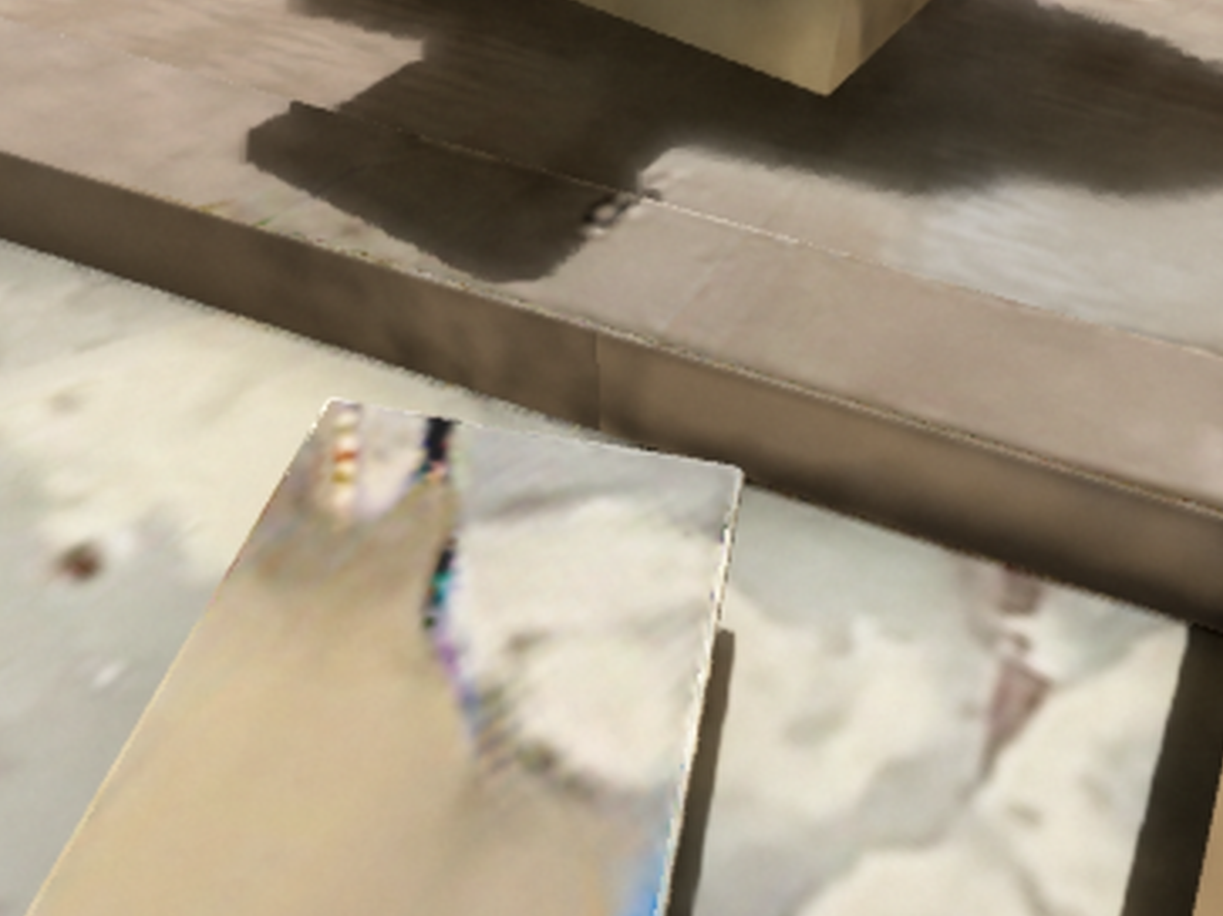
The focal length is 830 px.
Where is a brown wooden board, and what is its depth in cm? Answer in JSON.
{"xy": [439, 247], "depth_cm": 13.5}
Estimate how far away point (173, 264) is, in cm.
15.2
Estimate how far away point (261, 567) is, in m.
0.09
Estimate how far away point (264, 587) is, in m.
0.08
